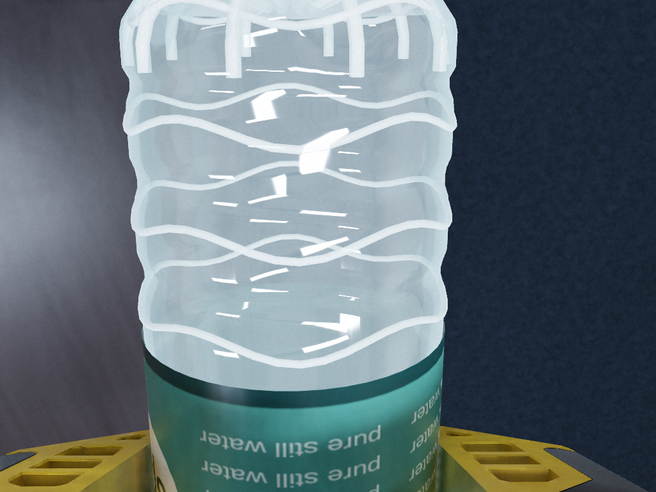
How far is pixel (23, 228) from me, looking through this camera? Give it in cm.
roughly 82.1 cm

Pixel (620, 44) — depth? Give it in cm.
roughly 30.4 cm

What's the distance from my viewpoint to pixel (525, 196)? Give it in cm.
roughly 32.5 cm

what depth is pixel (435, 474) at
Give it in cm.
roughly 15.2 cm

Where along the depth axis is pixel (453, 448), counting from the camera? Give it in cm.
roughly 14.6 cm

Would you say pixel (309, 487) lies more than 20 cm from where the camera is? Answer yes or no.
no

Please report the distance between the lens and pixel (337, 478). Give it in cm.
roughly 13.0 cm

